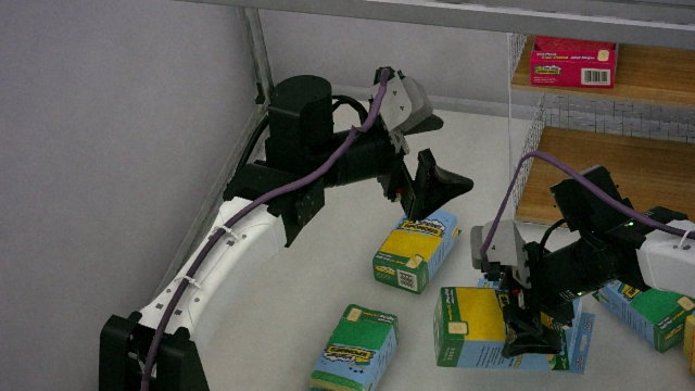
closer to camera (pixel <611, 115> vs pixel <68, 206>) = pixel <68, 206>
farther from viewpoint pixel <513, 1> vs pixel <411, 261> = pixel <411, 261>
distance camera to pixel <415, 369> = 1.8 m
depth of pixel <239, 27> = 2.1 m
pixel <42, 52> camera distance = 1.6 m
